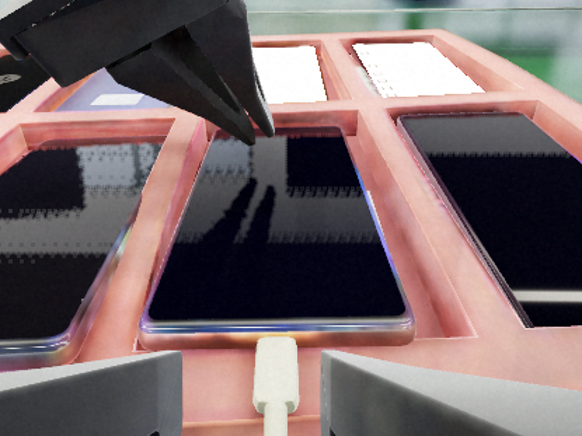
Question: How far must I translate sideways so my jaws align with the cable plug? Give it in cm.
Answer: Right: 0.6 centimetres.

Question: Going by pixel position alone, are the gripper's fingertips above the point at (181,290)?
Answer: No.

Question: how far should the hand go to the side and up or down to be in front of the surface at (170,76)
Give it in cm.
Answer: Left: 3.4 centimetres / up: 6.9 centimetres.

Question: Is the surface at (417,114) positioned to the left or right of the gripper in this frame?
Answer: Right.

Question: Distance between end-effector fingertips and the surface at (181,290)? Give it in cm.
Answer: 6.0 centimetres.

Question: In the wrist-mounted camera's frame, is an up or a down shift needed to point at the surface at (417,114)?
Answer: Up.

